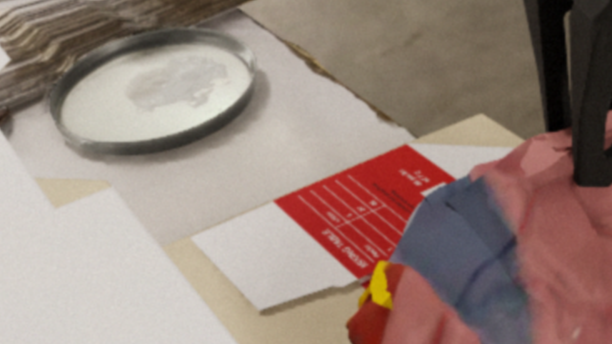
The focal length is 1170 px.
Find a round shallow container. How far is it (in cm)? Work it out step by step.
Position in the image: (129, 106)
Edges: (52, 117), (256, 66)
Apparent size = sqrt((256 - 52)**2 + (117 - 66)**2) = 210 px
True size ~ 14.8 cm
Depth = focal length * true size / apparent size = 1170 * 14.8 / 210 = 82.5 cm
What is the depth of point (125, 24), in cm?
91.0
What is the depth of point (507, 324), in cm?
39.3
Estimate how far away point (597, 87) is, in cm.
39.8
